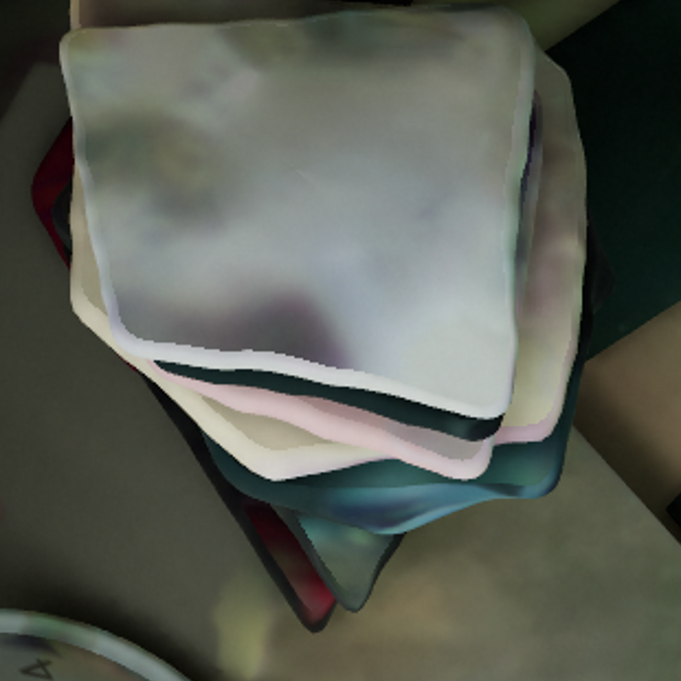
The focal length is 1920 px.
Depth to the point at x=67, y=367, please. I'd estimate 1.28 meters.
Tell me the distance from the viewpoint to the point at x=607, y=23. Estimated at 1.39 meters.
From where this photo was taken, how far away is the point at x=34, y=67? Estimated at 1.34 meters.
